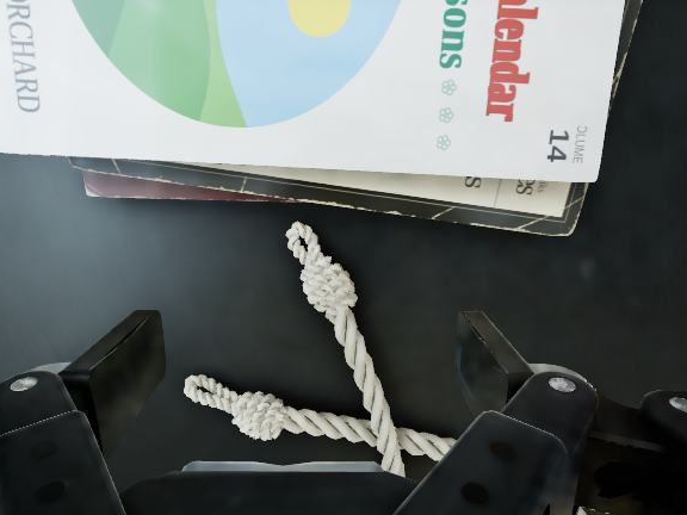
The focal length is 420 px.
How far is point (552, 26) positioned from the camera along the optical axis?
12.0 cm

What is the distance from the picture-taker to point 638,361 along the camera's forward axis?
203 millimetres

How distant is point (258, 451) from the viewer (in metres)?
0.21

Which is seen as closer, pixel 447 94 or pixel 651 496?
pixel 651 496

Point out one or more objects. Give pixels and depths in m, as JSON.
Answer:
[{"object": "white rope", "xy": [320, 290], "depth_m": 0.173}]

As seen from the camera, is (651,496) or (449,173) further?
(449,173)

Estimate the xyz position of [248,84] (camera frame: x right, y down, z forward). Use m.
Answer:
(-0.028, -0.051, 0.123)

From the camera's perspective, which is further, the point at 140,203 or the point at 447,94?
the point at 140,203

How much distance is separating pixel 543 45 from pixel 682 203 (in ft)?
0.38

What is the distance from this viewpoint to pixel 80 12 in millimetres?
118

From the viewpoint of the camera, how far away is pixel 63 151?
126 millimetres

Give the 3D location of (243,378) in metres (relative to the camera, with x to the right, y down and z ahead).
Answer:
(-0.047, 0.057, 0.201)

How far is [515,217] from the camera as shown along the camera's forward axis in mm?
150

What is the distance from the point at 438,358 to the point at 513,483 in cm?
15.3

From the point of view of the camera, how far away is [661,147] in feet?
0.58

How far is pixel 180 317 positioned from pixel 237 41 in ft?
0.40

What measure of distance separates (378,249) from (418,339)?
4.7 cm

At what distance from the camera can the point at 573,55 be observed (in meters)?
0.12
